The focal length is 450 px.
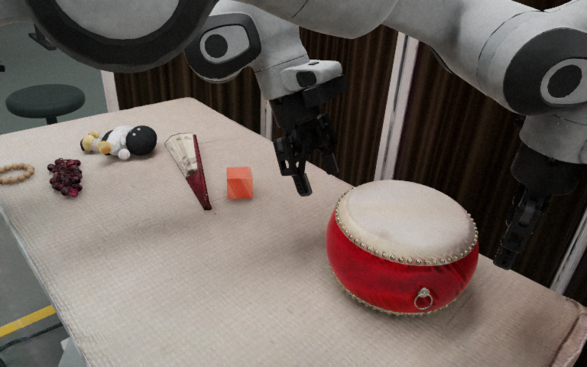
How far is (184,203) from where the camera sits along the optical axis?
90.3cm

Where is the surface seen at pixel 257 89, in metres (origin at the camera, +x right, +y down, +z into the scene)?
(-0.127, -0.330, 1.558)

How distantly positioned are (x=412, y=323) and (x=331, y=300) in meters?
0.12

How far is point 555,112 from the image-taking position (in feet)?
1.46

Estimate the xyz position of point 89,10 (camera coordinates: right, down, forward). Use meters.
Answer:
(-0.102, -0.087, 0.224)

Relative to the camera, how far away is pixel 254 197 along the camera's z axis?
3.072ft

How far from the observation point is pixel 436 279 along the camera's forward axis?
611 mm

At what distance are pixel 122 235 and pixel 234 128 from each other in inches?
20.49

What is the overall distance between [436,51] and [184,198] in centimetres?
58.4

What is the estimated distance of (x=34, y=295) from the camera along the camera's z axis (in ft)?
5.12

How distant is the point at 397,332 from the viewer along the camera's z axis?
646mm

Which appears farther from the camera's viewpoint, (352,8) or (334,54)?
(334,54)

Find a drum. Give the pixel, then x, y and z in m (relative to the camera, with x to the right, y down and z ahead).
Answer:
(377, 264), at (0.116, 0.113, 0.619)

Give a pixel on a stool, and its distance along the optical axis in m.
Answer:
(60,98), 1.959 m

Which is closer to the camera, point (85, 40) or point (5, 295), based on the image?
point (85, 40)

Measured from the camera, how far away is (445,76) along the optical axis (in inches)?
40.13

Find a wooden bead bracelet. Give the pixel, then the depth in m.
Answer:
[21, 166], 0.979 m

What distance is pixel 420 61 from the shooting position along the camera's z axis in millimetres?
1055

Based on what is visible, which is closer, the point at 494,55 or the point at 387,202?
the point at 494,55

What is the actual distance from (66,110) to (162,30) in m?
1.94

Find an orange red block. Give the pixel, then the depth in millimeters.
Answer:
(242, 183), 912 millimeters
